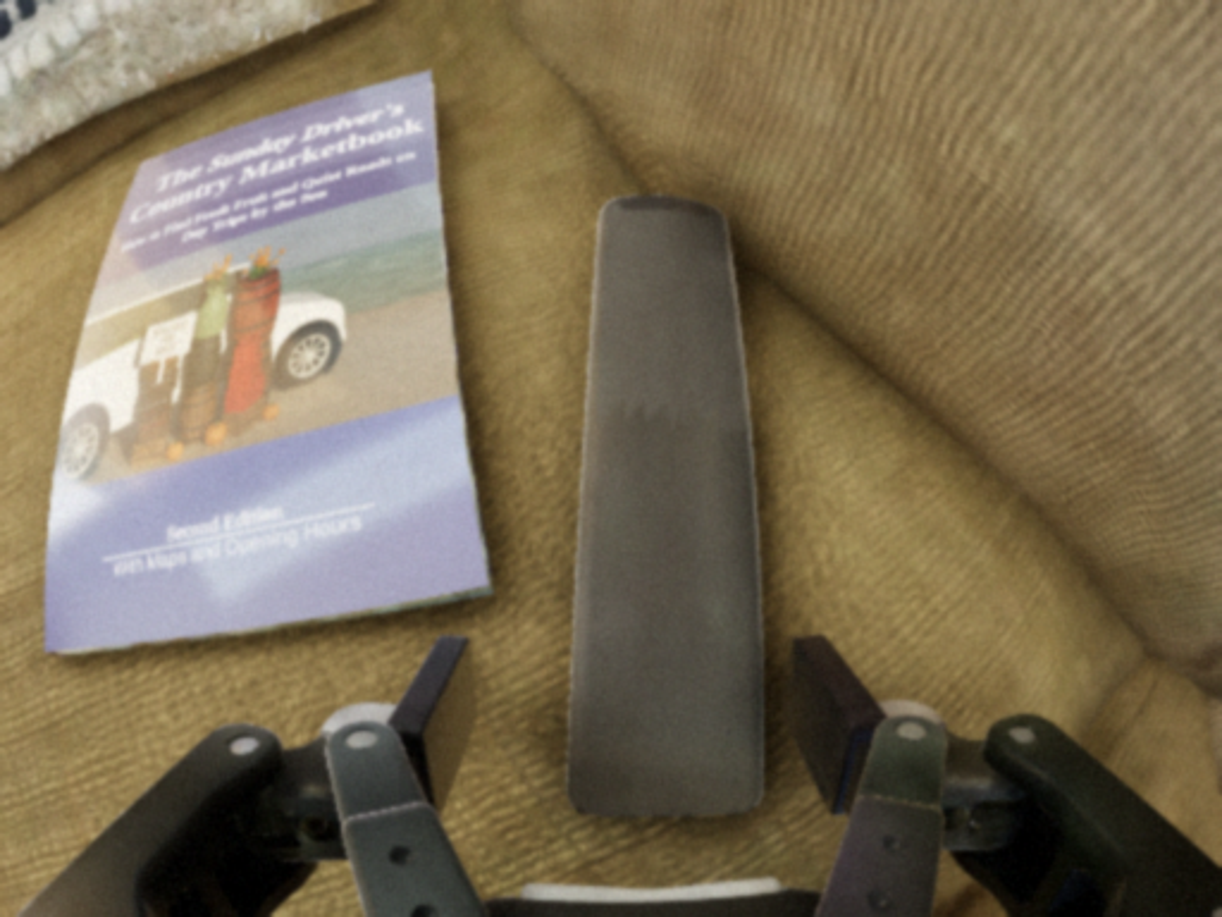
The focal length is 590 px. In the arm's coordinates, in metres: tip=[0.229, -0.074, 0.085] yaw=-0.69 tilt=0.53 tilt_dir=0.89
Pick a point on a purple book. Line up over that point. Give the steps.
Purple book: at (194, 457)
Going straight down, the gripper lands at: (630, 667)
Offset right in the image ≈ -0.129 m
Offset up in the image ≈ 0.051 m
Image right, in the arm's axes = (cos(yaw), sin(yaw)) = (cos(-0.69), sin(-0.69)) = (0.771, -0.637)
Image up, in the arm's axes = (-sin(yaw), cos(yaw)) = (0.637, 0.771)
Move = offset right · image right + offset up · image up = -0.129 · (0.771, -0.637) + 0.051 · (0.637, 0.771) = (-0.067, 0.121) m
Goal = tip + move = (0.229, -0.074) + (-0.067, 0.121) = (0.162, 0.047) m
Distance to move = √((-0.067)² + 0.121²) = 0.138 m
Lined up already (within 0.02 m)? 0.138 ≥ 0.02, so no
